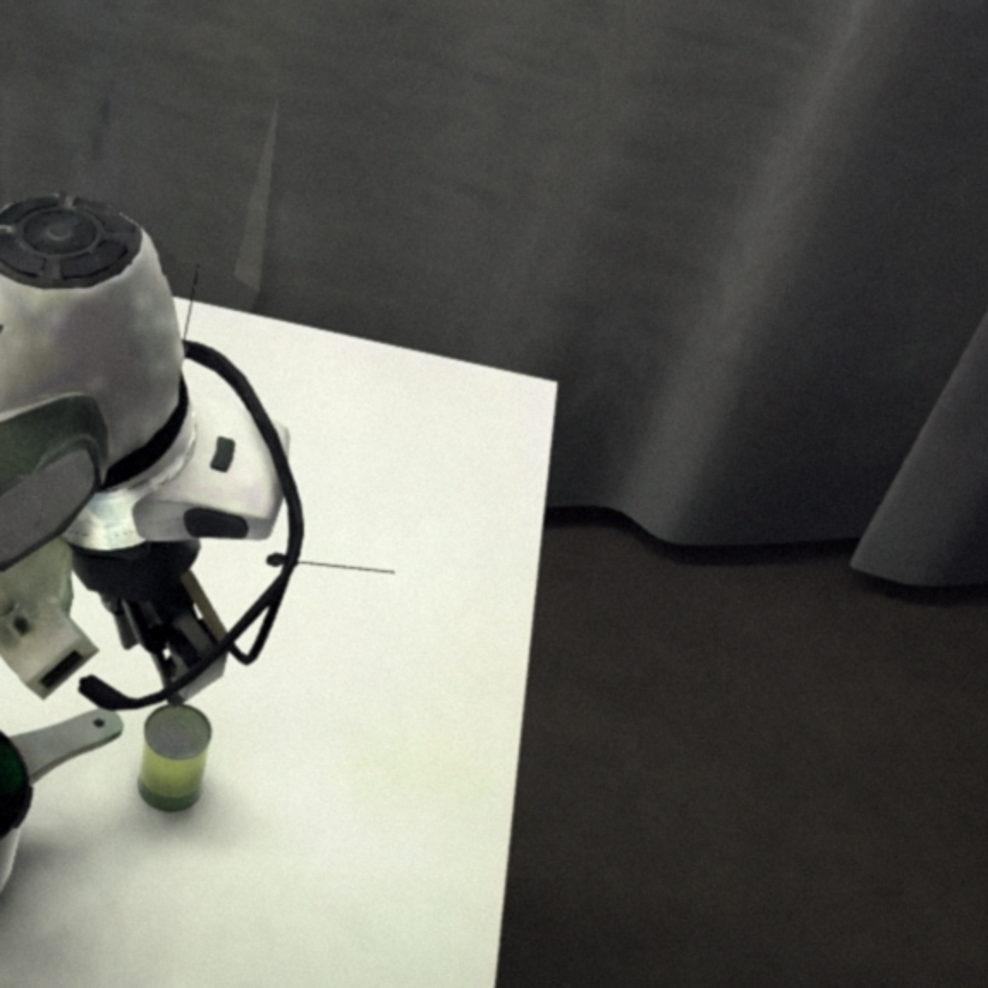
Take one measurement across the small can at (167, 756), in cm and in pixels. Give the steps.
Real size ≈ 4.1 cm
Endpoints: (141, 753), (206, 761)
Apparent size = √((206 - 141)² + (761 - 753)²) = 65 px
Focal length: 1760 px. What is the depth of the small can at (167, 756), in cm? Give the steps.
Distance = focal length × real size / apparent size = 1760 × 4.1 / 65 = 111.0 cm
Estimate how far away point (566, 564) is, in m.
2.427
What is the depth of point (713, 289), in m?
2.165
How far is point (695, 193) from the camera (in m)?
2.053
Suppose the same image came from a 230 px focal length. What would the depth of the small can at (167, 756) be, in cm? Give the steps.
Distance = focal length × real size / apparent size = 230 × 4.1 / 65 = 14.5 cm
